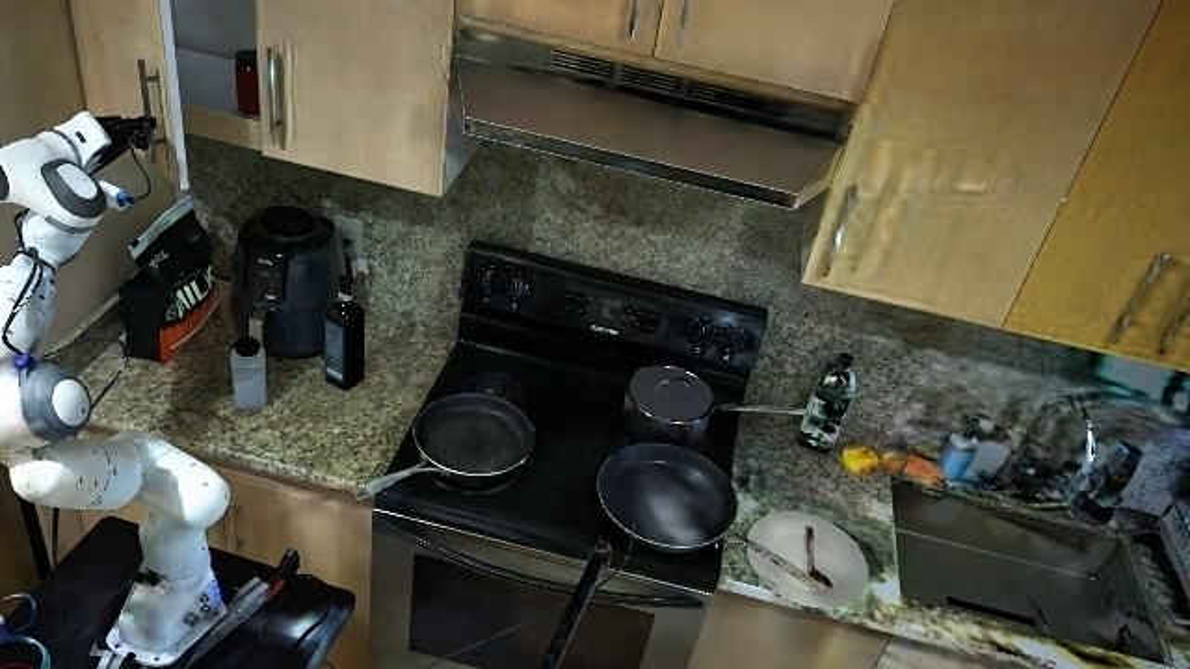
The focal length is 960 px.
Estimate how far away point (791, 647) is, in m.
2.196
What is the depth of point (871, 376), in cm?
242.3
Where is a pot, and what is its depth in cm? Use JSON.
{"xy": [631, 417], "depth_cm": 229.2}
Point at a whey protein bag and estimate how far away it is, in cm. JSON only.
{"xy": [158, 300], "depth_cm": 224.8}
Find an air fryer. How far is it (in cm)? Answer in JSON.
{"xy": [281, 251], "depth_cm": 226.2}
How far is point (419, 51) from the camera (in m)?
1.863
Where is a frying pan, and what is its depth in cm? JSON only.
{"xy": [694, 497], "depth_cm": 217.2}
